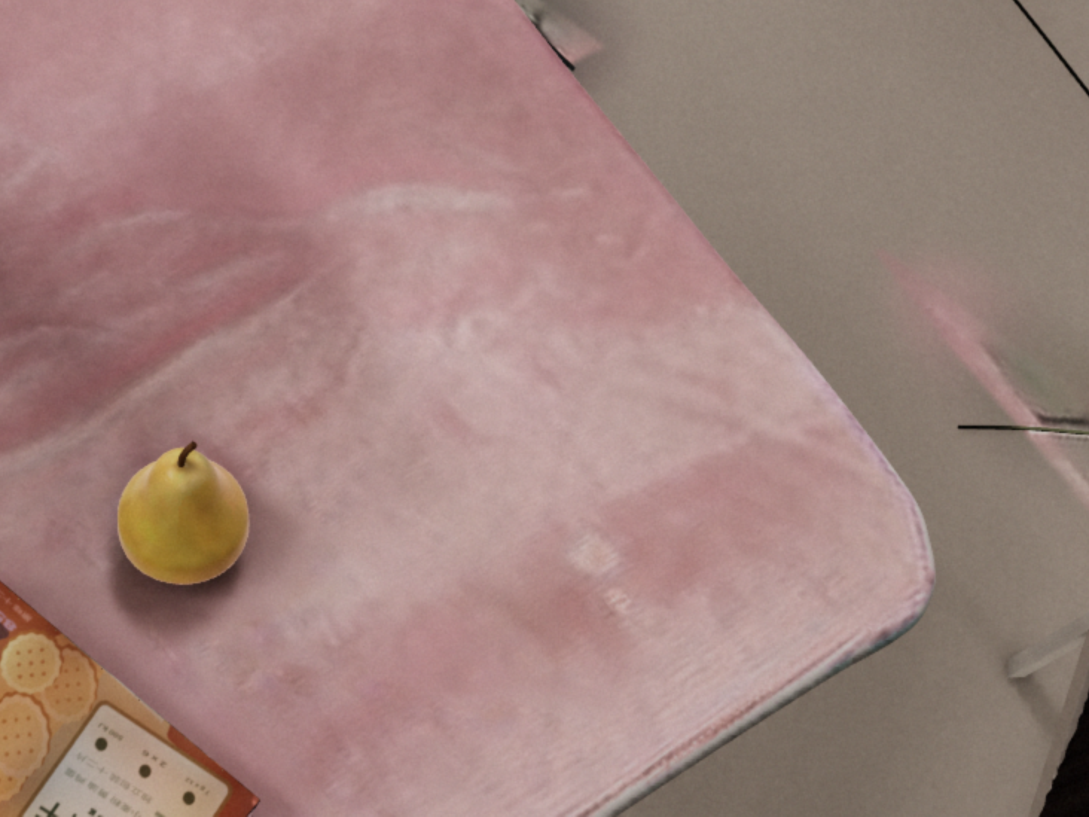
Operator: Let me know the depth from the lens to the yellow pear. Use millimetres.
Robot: 913
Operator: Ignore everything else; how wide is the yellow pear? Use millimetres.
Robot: 72
